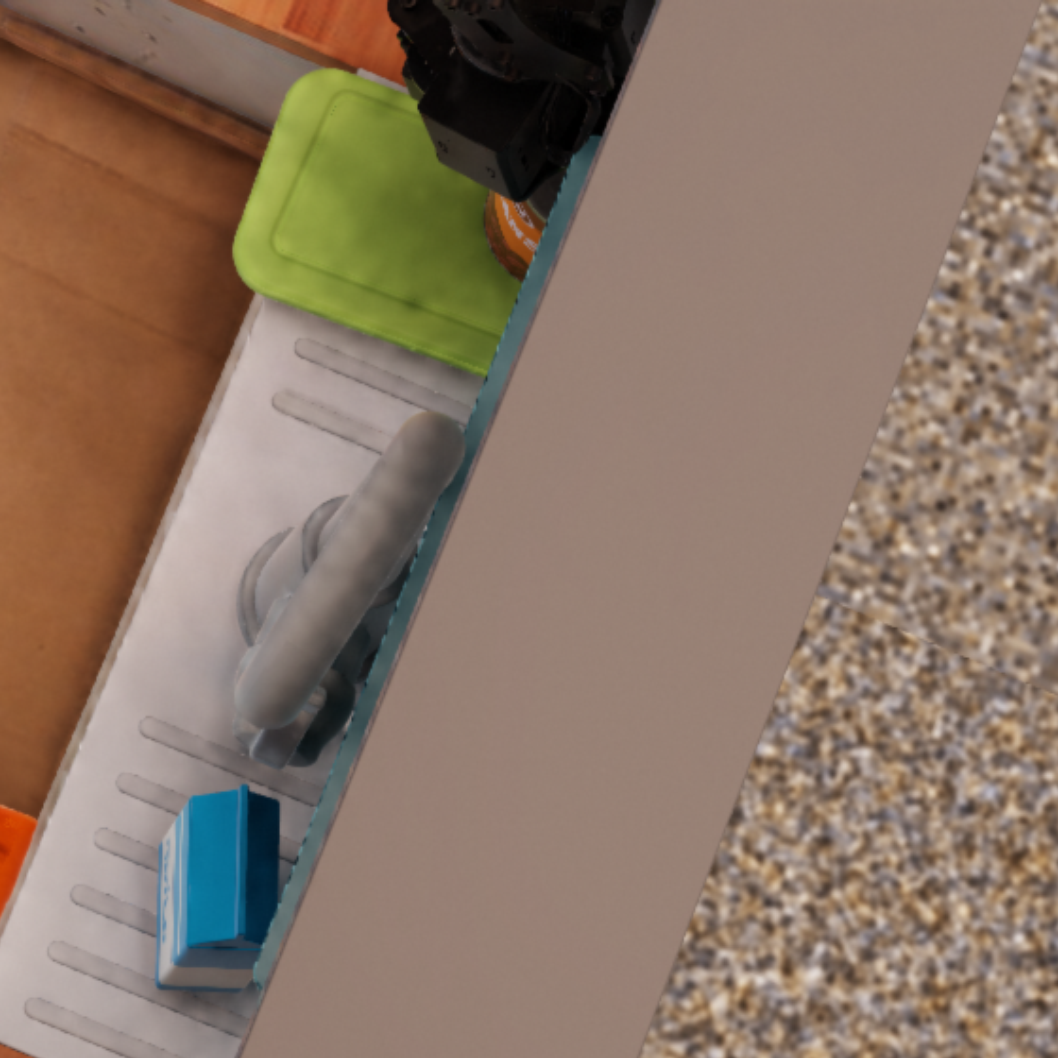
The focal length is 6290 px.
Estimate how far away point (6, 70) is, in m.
1.997
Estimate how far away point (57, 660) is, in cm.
195.0
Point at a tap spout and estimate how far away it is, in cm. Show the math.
Position in the image: (418, 463)
Edges: (260, 727), (440, 413)
Size in pixels = sqrt((440 - 260)^2 + (727 - 413)^2) = 362 px
Real size: about 9.5 cm
Distance = focal length * real size / size in pixels = 6290 * 9.5 / 362 = 165.1 cm
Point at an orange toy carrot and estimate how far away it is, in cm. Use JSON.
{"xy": [0, 845], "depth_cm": 189.8}
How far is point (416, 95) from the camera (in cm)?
180.3
